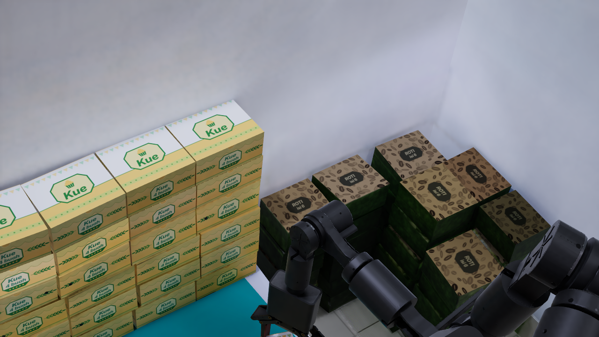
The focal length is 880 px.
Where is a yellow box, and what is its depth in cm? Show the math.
Position in the image: (227, 145)
Edge pixels: (205, 110), (232, 169)
Span in pixels = sqrt((232 - 205)^2 + (169 - 110)^2) = 65 px
True span ≈ 13.1 cm
Depth = focal length * true span / span in pixels = 880 * 13.1 / 65 = 177.4 cm
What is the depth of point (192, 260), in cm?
180.2
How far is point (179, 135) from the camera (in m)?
1.68
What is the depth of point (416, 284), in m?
2.15
